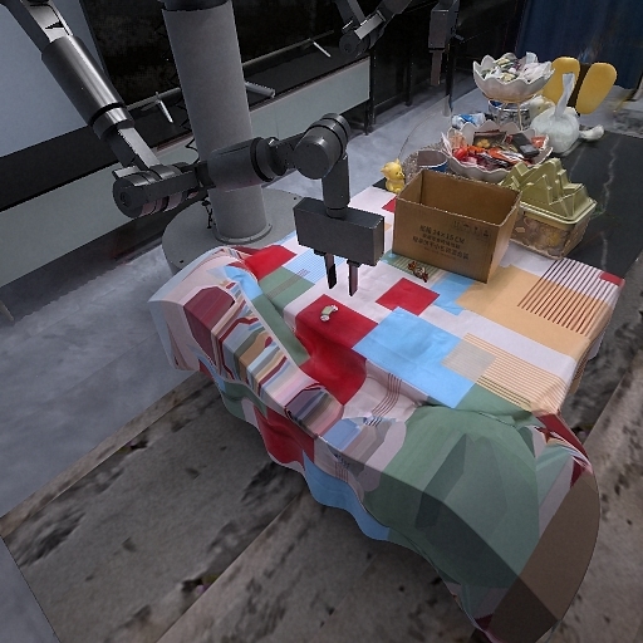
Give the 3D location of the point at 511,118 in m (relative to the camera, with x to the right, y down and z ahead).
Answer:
(0.629, -0.670, 1.533)

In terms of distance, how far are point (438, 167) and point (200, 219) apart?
31.21 inches

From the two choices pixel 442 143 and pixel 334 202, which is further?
pixel 442 143

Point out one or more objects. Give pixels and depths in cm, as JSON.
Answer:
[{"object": "brown cardboard box", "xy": [459, 227], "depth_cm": 97.4}, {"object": "white scalloped bowl", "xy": [520, 86], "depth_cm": 115.4}, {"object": "olive green mountain-shaped lid", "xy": [553, 183], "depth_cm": 101.8}]

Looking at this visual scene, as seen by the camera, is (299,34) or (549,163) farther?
(299,34)

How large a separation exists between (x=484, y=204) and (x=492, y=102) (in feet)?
2.271

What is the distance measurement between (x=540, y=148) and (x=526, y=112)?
1.260 feet

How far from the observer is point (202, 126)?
118.4 cm

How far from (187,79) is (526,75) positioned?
85.1 cm

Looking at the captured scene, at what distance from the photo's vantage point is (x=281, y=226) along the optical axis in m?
1.473

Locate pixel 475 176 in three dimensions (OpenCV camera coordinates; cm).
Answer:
(39.8, -37.5, 119.9)

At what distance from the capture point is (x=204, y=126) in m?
1.182

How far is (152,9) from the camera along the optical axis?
172.9 cm

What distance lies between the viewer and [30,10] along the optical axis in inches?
28.80

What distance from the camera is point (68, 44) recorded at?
29.14 inches

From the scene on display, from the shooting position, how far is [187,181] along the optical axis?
0.806 meters

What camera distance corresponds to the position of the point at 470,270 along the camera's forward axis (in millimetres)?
1030

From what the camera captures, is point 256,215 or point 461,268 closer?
point 461,268
